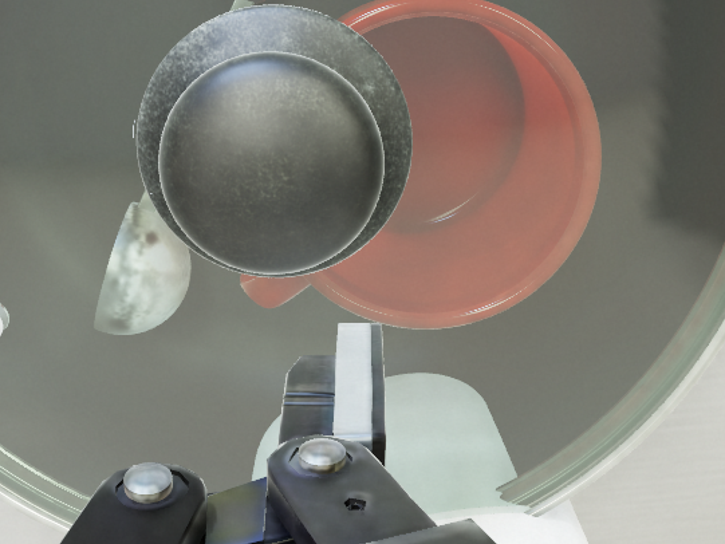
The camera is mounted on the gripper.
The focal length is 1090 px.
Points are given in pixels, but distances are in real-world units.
How far off is pixel (409, 126) from pixel (248, 507)? -> The distance of pixel (248, 507) from pixel (409, 126) is about 0.133 m.
Can you tell me whether pixel (409, 126) or pixel (248, 507) is closer to the camera? -> From the camera's viewpoint, the closer of pixel (409, 126) and pixel (248, 507) is pixel (248, 507).
Is pixel (370, 75) more than 0.4 m from where the picture was taken? Return a boolean. -> false
pixel (342, 136) further from lens than pixel (308, 532)
Return a boolean. -> true
Find the distance between pixel (146, 90) and pixel (308, 532). -> A string stretched from pixel (146, 90) to pixel (308, 532) would measure 0.145 m.
Estimate, in the real 3D scene, the distance from pixel (342, 136) to pixel (212, 166). -> The Euclidean distance from pixel (342, 136) to pixel (212, 166) measures 0.026 m.
